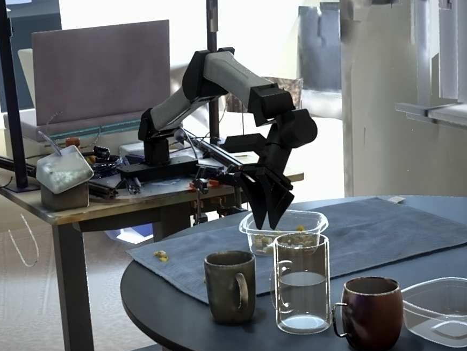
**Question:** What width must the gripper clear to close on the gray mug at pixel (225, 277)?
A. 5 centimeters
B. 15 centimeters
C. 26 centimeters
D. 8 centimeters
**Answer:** D

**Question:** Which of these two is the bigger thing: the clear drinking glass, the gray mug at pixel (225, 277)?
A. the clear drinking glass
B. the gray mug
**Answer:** A

